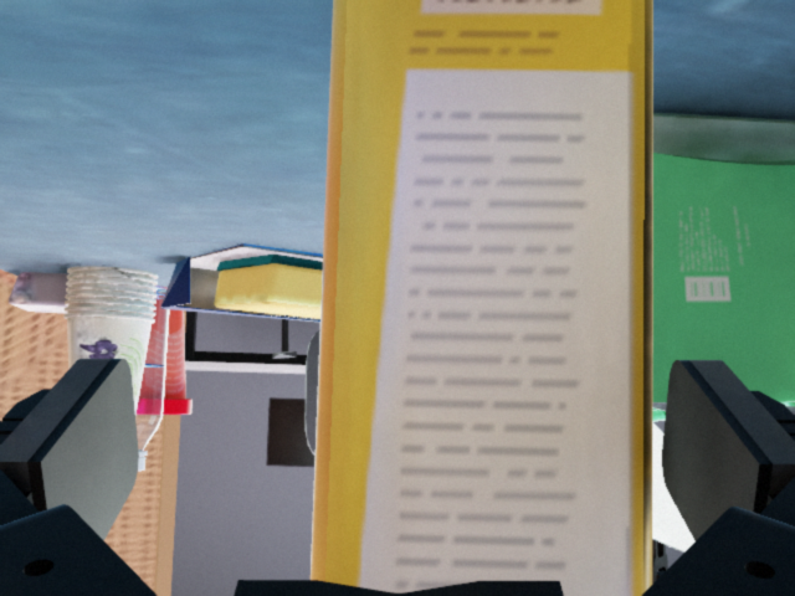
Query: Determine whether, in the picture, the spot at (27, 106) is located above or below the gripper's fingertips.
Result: Above.
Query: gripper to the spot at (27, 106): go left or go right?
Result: Left.
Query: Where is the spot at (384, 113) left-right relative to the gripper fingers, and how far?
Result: Left 0.3 centimeters.
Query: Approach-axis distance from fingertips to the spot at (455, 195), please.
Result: 0.6 centimeters.
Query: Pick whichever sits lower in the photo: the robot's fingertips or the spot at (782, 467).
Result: The spot at (782, 467).
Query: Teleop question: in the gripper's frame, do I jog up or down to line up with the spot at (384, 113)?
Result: Up.
